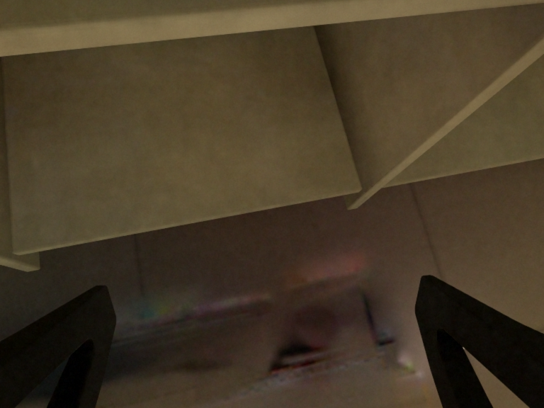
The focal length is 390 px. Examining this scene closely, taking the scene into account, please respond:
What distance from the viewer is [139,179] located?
1.901ft

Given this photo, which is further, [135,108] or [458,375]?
[135,108]

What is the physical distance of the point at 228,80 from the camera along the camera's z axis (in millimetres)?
646

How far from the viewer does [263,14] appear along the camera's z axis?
20.8 centimetres

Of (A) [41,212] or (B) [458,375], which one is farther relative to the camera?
(A) [41,212]

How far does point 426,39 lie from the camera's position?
403 millimetres

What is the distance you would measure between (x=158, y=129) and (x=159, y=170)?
6.7 centimetres

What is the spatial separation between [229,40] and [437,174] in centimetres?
41.3

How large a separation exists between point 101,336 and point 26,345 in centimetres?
3.2

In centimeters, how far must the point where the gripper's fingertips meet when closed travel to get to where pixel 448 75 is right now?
35.2

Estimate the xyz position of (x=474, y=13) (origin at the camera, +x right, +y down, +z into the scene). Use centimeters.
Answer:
(17.3, -16.2, 33.6)

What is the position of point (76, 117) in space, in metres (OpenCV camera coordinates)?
(-0.295, -0.130, 0.594)

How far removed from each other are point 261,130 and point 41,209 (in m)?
0.339

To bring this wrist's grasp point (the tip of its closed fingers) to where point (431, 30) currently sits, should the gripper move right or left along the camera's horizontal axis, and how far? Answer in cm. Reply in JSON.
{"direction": "right", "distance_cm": 16.2}

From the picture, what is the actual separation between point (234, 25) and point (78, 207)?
0.440 meters

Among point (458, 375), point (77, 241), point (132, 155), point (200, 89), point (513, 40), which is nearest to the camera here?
point (458, 375)

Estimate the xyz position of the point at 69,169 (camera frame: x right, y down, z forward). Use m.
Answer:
(-0.294, -0.050, 0.570)

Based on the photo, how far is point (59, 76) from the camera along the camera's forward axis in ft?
2.001

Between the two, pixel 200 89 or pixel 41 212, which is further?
pixel 200 89

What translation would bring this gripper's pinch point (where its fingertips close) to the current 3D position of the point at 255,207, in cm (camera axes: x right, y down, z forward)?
(-2.3, -2.2, 47.5)

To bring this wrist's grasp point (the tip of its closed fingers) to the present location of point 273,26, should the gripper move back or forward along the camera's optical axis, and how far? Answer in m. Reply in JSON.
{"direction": "forward", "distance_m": 0.104}

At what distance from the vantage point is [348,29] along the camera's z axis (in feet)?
1.872

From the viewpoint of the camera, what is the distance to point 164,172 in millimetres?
587

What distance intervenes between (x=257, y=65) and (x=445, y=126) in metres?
0.362

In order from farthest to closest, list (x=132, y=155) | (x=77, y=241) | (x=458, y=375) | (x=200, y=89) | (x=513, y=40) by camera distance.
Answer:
(x=200, y=89) → (x=132, y=155) → (x=77, y=241) → (x=513, y=40) → (x=458, y=375)

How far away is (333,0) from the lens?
0.211 meters

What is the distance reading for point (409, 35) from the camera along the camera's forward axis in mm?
432
